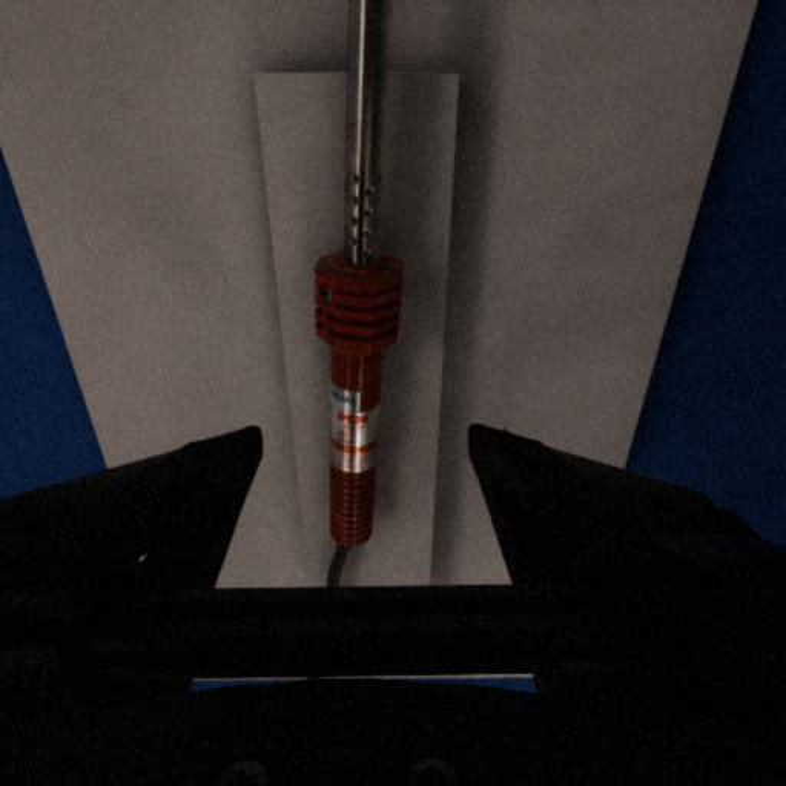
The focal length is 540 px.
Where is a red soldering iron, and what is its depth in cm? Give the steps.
Location: (350, 329)
Edges: (314, 268), (403, 276)
Span in pixels = √((403 - 314)² + (276 - 268)²) = 89 px
Actual span ≈ 2.5 cm
Depth = focal length × actual span / span in pixels = 540 × 2.5 / 89 = 15.2 cm
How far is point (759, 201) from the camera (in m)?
0.194
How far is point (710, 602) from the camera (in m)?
0.075
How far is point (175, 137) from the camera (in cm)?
16.5
